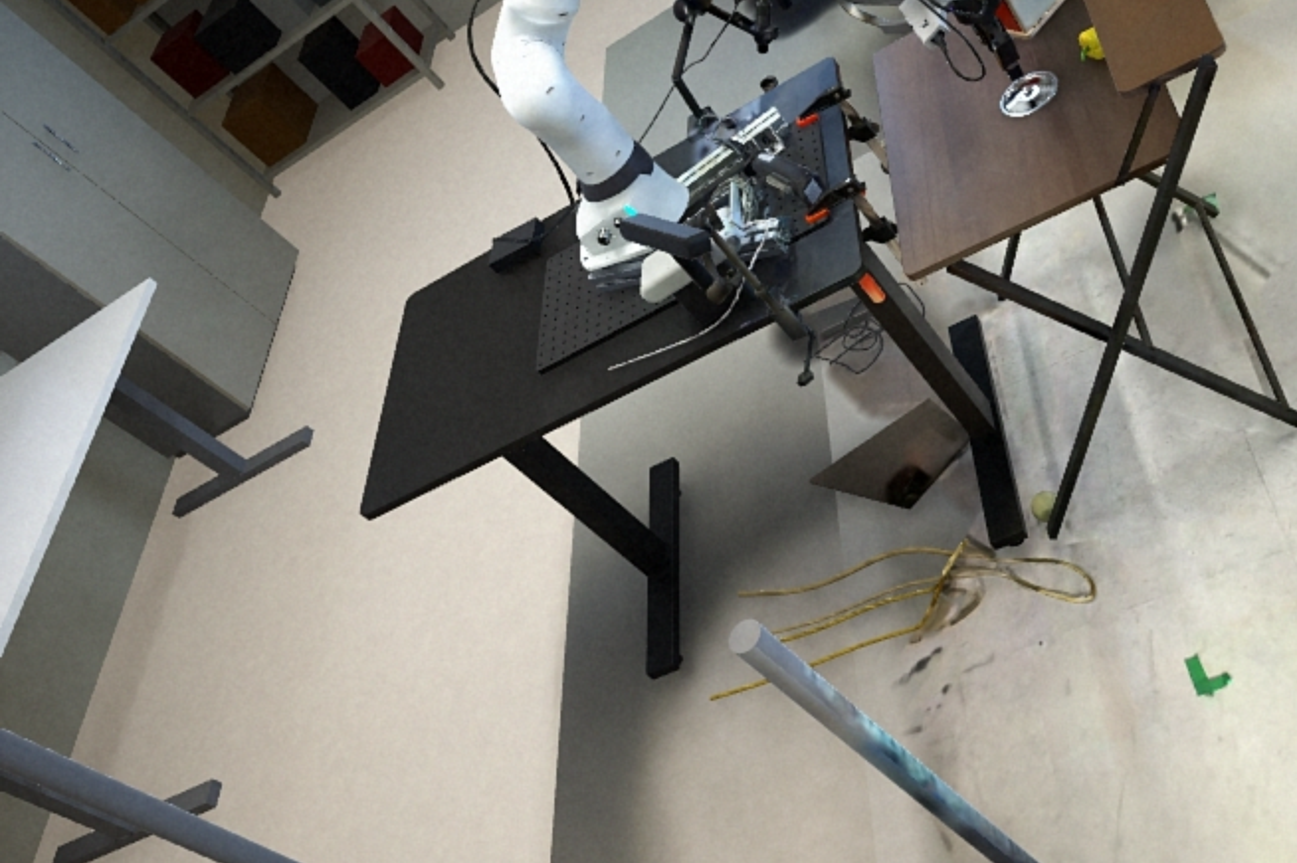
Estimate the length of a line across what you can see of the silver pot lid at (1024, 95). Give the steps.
Physical size ≈ 9.9 cm
Edge pixels: (1000, 108), (1057, 79)
Size in the image = √((1057 − 1000)² + (108 − 79)²) = 64 px
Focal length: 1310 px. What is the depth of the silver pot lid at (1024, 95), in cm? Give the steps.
Distance from the camera = focal length × physical size / size in the image = 1310 × 9.9 / 64 = 202.6 cm
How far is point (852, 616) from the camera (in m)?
2.62
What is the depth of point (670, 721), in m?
2.74
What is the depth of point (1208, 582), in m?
2.23
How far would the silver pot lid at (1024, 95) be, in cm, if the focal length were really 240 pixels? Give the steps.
Distance from the camera = focal length × physical size / size in the image = 240 × 9.9 / 64 = 37.1 cm
